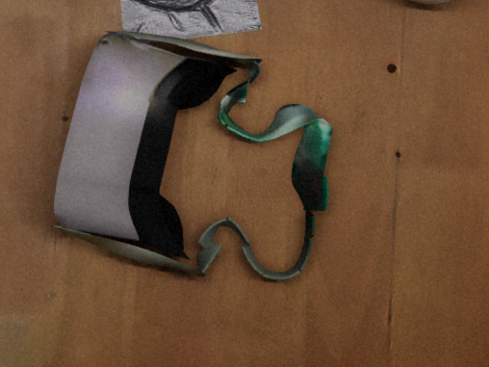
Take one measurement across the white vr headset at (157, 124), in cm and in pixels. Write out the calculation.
True span ≈ 19.5 cm
Edges: (123, 256), (180, 38)
Span in pixels = sqrt((180 - 123)^2 + (256 - 38)^2) = 225 px
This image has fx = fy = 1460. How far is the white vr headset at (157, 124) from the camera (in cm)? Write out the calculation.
Distance from the camera = focal length * true span / span in pixels = 1460 * 19.5 / 225 = 126.5 cm
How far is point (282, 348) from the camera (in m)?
1.301
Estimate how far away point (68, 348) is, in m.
1.309
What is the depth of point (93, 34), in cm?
134.8
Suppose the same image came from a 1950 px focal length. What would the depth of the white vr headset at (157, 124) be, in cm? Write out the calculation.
Distance from the camera = focal length * true span / span in pixels = 1950 * 19.5 / 225 = 169.0 cm
